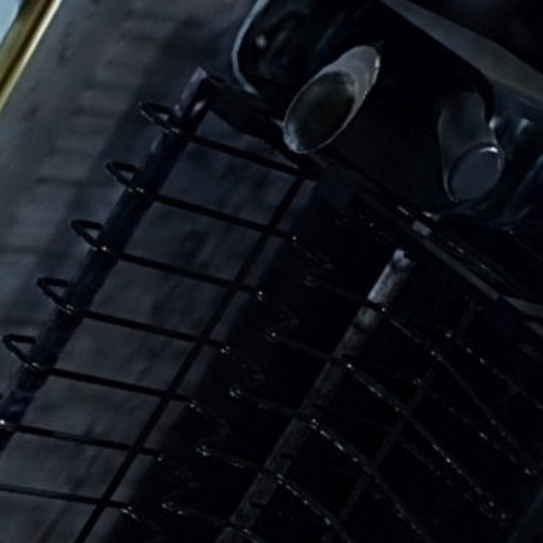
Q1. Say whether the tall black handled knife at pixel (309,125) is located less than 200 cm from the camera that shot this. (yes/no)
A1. Yes

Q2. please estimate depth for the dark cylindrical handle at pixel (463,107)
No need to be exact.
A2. Depth: 102 cm.

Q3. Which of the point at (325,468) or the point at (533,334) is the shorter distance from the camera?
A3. It's the point at (533,334).

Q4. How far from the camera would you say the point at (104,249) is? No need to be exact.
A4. Roughly 111 cm from the viewpoint.

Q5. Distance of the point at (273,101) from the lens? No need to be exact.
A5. It's roughly 111 cm from the lens.

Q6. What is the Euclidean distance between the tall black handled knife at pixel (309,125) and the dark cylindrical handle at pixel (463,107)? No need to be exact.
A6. Looks like 11 cm.

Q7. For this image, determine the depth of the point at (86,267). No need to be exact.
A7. Its depth is about 112 cm.

